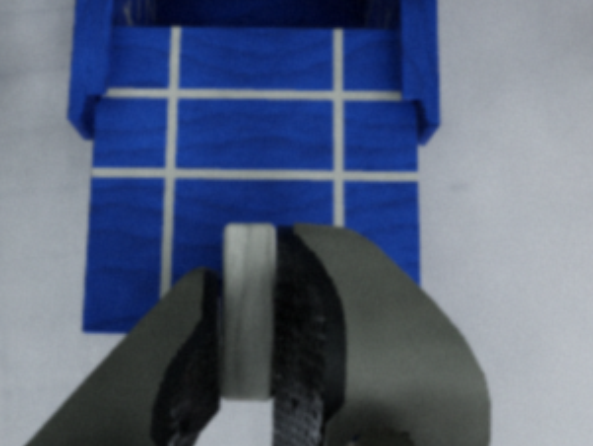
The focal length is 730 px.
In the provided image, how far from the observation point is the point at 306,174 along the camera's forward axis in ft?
0.51

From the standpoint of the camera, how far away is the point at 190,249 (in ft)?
0.50

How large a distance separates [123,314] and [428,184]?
112 mm

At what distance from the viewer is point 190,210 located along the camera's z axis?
0.506 feet

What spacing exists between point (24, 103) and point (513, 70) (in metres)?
0.15

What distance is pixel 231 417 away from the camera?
20.9 cm

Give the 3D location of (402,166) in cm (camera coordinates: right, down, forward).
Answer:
(2.2, -1.2, 15.8)

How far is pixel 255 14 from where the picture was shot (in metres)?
0.22

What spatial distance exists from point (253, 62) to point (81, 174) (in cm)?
8.5

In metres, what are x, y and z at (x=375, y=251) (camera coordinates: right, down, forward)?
(0.010, 0.004, 0.096)

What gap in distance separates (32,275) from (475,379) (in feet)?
0.53

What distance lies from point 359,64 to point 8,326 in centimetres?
12.8

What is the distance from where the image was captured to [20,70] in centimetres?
22.7

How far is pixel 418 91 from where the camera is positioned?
0.16 meters

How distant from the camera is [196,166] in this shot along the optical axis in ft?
0.51

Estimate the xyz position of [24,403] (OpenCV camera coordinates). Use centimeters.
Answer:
(-7.9, 5.2, 20.7)

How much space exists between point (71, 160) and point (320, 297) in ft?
0.50

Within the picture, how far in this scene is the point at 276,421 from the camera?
0.404 ft
